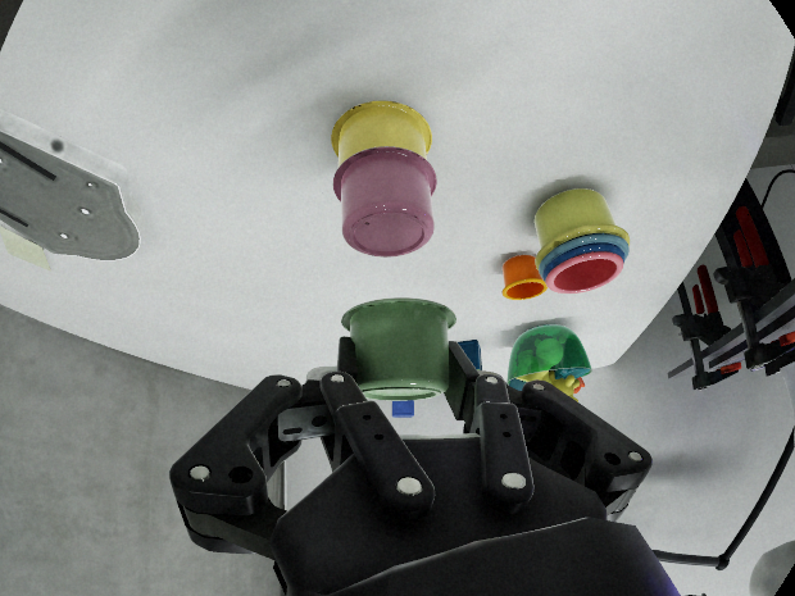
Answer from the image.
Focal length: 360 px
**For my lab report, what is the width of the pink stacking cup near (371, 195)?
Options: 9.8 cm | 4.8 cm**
4.8 cm

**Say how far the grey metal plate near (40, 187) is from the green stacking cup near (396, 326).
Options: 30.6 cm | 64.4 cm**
30.6 cm

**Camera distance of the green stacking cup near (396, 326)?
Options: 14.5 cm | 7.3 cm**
14.5 cm

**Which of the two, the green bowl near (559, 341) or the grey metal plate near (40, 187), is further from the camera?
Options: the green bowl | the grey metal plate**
the green bowl

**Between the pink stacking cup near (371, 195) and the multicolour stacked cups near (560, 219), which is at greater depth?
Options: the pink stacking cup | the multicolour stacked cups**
the multicolour stacked cups

